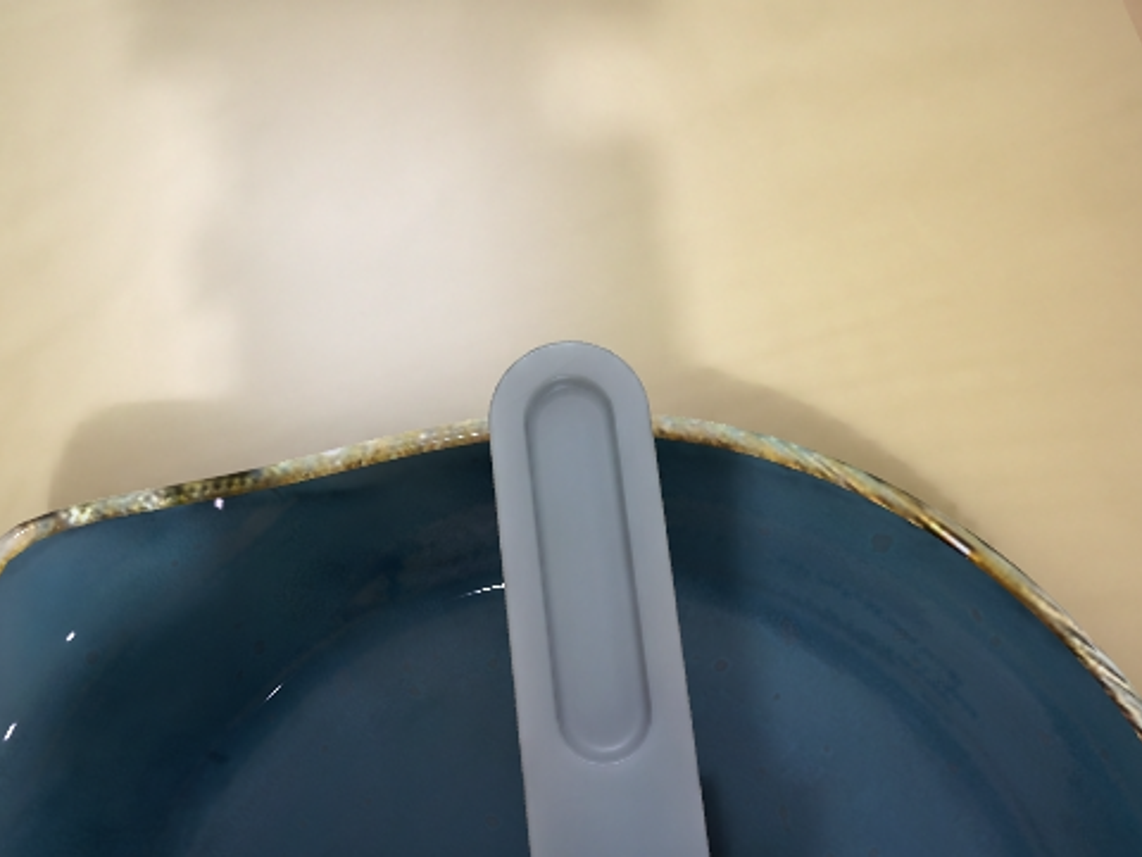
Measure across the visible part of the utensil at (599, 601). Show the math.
Real size ≈ 1.9 cm
Endpoints: (507, 611), (675, 594)
Apparent size = √((675 - 507)² + (611 - 594)²) = 169 px
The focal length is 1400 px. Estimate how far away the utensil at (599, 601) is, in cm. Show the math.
Distance from the camera = focal length × real size / apparent size = 1400 × 1.9 / 169 = 15.7 cm
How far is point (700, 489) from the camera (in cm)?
22.0
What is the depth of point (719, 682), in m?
0.22
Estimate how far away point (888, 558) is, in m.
0.21
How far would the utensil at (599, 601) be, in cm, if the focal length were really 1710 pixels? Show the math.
Distance from the camera = focal length × real size / apparent size = 1710 × 1.9 / 169 = 19.2 cm
